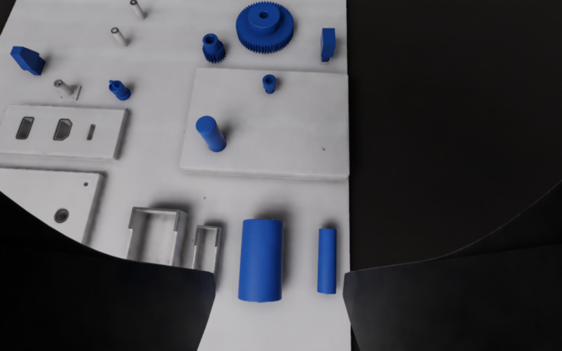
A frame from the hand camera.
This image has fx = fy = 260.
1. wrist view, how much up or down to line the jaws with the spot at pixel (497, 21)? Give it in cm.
Approximately 14.2 centimeters up.
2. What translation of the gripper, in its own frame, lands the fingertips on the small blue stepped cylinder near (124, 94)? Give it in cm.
In the end effector's own frame, reaching the small blue stepped cylinder near (124, 94) takes a move of 15.5 centimeters to the left, 6.5 centimeters up and 18.8 centimeters forward.
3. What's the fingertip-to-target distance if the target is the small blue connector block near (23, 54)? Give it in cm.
My estimate: 33.4 centimeters.
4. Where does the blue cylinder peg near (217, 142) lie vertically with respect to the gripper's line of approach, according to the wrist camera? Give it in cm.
Offset is 2.9 centimeters up.
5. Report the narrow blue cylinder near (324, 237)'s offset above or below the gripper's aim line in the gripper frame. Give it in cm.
The TCP, moving up or down in the gripper's own frame to center on the narrow blue cylinder near (324, 237), needs to go 4.2 centimeters down.
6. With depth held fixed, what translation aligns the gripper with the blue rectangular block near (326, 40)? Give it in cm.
Move 4.4 centimeters to the right and 11.5 centimeters up to align with the blue rectangular block near (326, 40).
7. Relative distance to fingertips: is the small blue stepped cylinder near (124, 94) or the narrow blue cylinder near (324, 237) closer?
Closest is the narrow blue cylinder.
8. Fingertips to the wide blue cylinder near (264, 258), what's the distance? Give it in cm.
About 8.6 centimeters.
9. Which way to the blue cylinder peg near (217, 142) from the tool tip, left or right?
The answer is left.
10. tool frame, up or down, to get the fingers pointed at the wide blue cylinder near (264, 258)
For pointing at the wide blue cylinder near (264, 258), the required vertical shift in the gripper frame is down.
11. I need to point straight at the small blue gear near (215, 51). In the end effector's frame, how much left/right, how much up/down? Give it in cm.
To center the small blue gear near (215, 51) on the tool axis, the gripper moves 6.6 centimeters to the left and 10.7 centimeters up.
